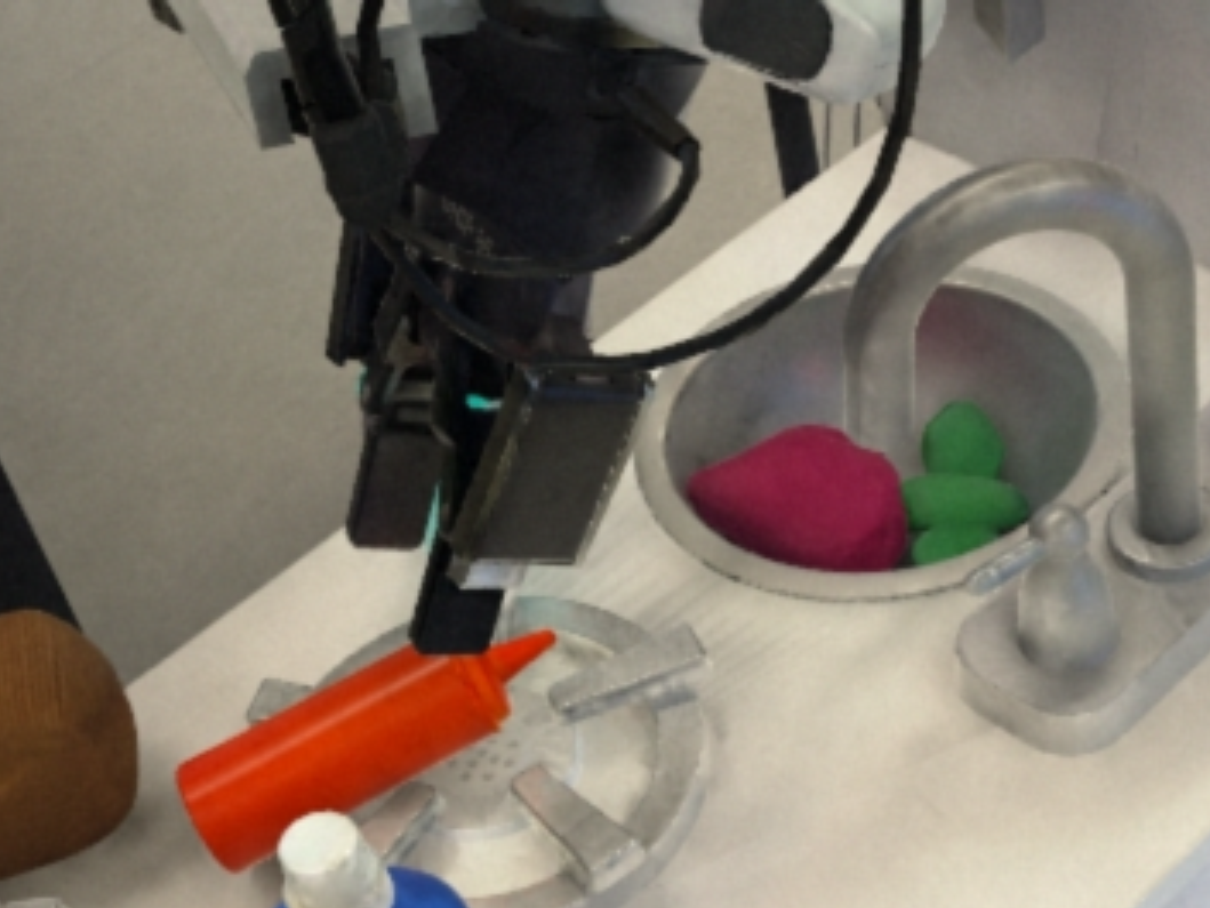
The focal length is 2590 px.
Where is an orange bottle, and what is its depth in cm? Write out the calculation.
Location: (248, 796)
Edges: (196, 826), (551, 631)
Apparent size = sqrt((551 - 196)**2 + (826 - 631)**2) = 405 px
Real size ~ 11.3 cm
Depth = focal length * real size / apparent size = 2590 * 11.3 / 405 = 72.3 cm
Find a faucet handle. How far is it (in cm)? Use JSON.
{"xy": [1060, 567], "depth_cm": 72.5}
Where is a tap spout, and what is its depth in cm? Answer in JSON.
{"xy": [1174, 416], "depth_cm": 72.9}
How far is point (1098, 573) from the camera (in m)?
0.734
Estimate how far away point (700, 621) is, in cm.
80.3
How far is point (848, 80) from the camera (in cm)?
58.6
